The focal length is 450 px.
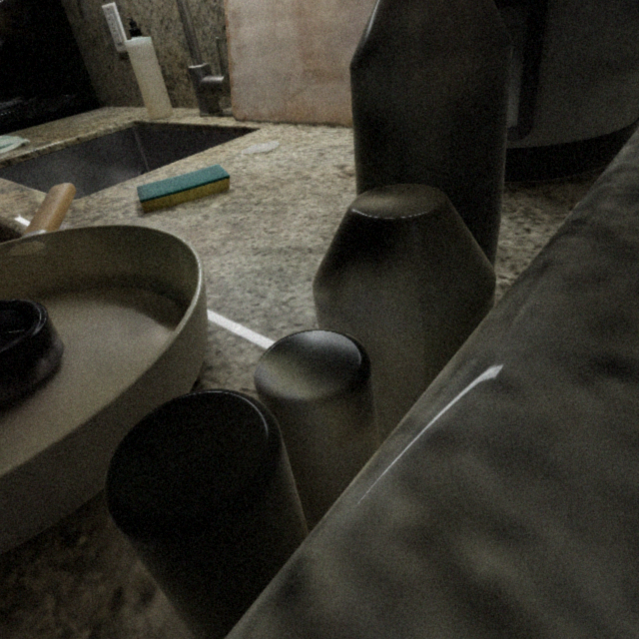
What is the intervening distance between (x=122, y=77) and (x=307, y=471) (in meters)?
1.535

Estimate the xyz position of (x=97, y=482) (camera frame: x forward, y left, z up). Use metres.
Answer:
(0.209, 0.104, -0.076)

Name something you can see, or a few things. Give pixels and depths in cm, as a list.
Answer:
- white soap bottle (143,47): 101.0 cm
- green sponge (213,183): 56.3 cm

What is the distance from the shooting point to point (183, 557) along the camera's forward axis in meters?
0.082

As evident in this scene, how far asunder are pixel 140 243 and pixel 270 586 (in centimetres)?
34.6

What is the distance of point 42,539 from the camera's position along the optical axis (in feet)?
0.682

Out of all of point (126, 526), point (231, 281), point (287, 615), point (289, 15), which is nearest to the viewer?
point (287, 615)

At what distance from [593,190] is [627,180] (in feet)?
0.034

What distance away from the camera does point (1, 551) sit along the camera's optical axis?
193 mm

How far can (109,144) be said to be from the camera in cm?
114.1

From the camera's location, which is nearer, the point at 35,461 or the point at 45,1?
the point at 35,461

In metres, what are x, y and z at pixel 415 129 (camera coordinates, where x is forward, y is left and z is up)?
(0.179, -0.039, 0.077)

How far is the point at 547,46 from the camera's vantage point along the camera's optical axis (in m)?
0.388

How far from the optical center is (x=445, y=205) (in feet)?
0.449

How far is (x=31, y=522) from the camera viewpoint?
0.630 feet

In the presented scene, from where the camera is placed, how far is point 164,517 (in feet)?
0.265

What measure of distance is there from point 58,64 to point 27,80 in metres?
0.342

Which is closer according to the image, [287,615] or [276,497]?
[287,615]
